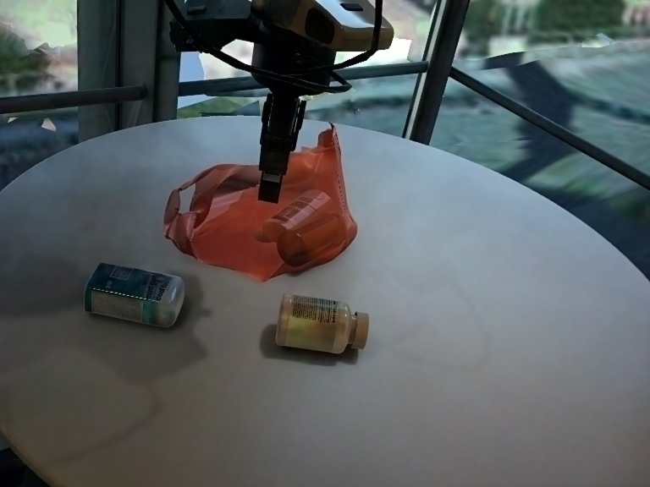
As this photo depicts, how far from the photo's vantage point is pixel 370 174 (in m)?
1.16

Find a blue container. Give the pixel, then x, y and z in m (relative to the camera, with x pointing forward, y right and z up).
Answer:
(120, 293), at (0.739, -0.210, -0.052)

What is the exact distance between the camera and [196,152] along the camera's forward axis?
111.3cm

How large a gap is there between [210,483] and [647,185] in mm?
1425

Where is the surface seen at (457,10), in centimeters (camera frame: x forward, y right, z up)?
(195.7, 36.1, 63.6)

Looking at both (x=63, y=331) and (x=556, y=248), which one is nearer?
(x=63, y=331)

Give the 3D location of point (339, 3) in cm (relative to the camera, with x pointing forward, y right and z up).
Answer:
(59.1, 1.2, 19.8)

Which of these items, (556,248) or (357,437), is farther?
(556,248)

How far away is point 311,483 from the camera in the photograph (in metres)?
0.63

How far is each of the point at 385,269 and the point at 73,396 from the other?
0.43 m

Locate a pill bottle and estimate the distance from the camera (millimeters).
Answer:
(302, 327), 739 millimeters

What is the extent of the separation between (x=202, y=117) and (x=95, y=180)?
0.945ft

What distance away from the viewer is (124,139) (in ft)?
3.64

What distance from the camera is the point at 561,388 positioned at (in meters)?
0.80

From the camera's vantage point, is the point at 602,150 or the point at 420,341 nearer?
the point at 420,341

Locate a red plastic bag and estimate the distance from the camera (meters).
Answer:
(272, 232), 0.848 meters

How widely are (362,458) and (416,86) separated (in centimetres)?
181.5

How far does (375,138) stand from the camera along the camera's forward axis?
1.28 meters

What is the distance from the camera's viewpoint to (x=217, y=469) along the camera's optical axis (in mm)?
622

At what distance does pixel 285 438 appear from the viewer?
66.5 cm
